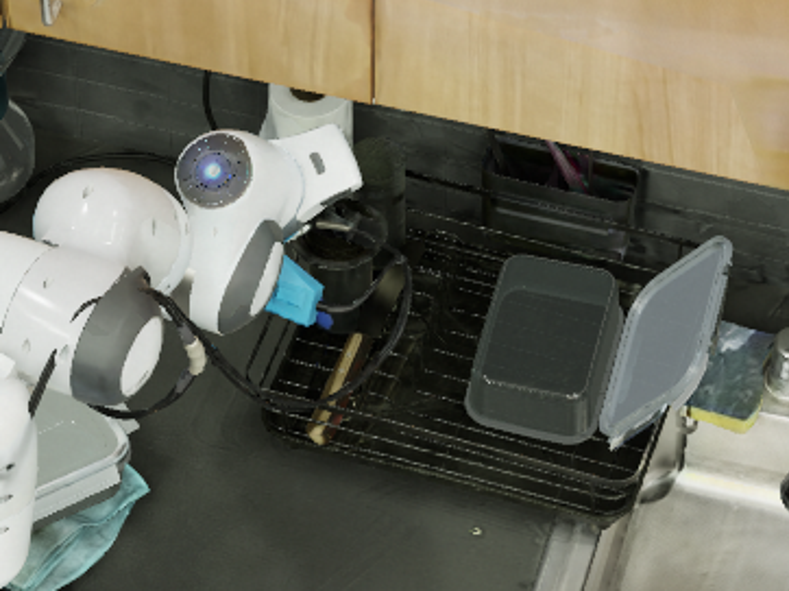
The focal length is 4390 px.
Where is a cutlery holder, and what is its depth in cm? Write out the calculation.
Position in the image: (556, 225)
Opposite edges: (481, 177), (634, 215)
Size in the image = √((634 - 481)² + (215 - 177)²) = 158 px
Physical size ≈ 15.5 cm
Depth = focal length · physical size / size in the image = 4390 · 15.5 / 158 = 430.7 cm
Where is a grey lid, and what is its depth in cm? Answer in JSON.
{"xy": [681, 328], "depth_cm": 423.4}
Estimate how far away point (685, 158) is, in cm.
386.3
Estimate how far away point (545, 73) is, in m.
3.82
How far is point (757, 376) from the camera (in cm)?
433.4
